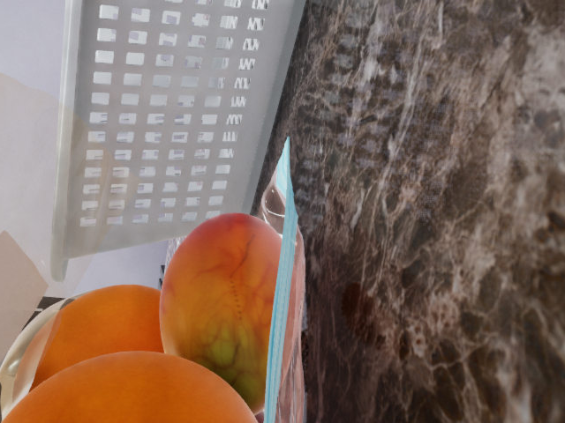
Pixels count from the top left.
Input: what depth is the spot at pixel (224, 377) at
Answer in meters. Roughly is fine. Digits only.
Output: 0.20
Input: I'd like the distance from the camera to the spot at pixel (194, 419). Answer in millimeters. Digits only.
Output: 154
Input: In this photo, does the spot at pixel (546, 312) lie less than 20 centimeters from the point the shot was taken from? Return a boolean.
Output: True
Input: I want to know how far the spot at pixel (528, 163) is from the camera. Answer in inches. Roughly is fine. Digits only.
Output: 6
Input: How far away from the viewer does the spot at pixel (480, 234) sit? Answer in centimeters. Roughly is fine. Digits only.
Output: 16
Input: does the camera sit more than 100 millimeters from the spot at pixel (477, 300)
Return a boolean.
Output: True
